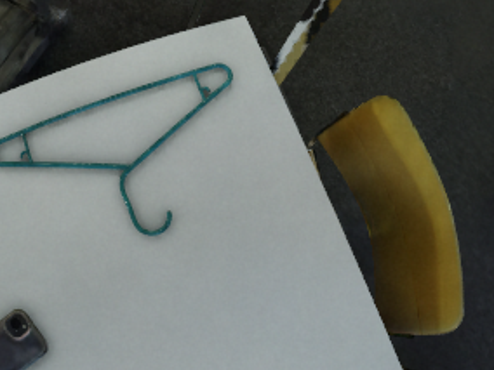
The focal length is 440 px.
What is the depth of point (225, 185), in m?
0.690
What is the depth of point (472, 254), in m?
1.682
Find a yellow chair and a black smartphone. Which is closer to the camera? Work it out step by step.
Yellow chair: at (407, 240), depth ~ 89.4 cm
Black smartphone: at (0, 355), depth ~ 52.6 cm
Comparison: 52.6 < 89.4
Closer: black smartphone
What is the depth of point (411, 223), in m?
0.881
